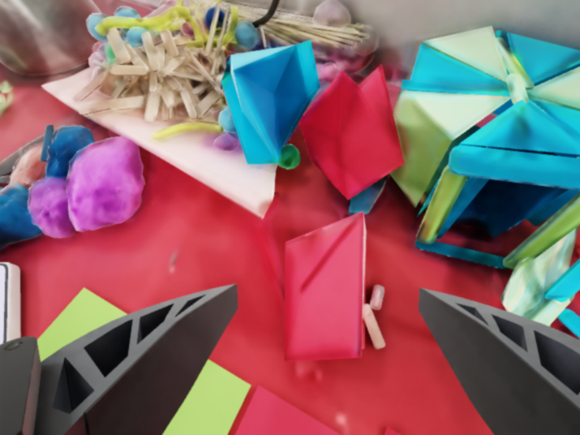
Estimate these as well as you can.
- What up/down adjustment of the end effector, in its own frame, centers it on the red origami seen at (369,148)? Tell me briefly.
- Should be 3 inches up.
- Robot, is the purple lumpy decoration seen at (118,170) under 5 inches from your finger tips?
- nope
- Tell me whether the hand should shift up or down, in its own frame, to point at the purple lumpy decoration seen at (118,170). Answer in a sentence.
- Shift up.
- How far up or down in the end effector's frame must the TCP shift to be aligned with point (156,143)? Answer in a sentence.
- Move 3 inches up.
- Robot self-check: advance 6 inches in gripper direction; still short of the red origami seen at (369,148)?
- nope
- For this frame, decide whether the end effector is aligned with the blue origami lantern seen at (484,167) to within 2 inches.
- nope
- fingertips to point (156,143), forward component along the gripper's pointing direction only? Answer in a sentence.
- It's 5 inches.
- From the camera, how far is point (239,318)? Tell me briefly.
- Depth: 8 inches.
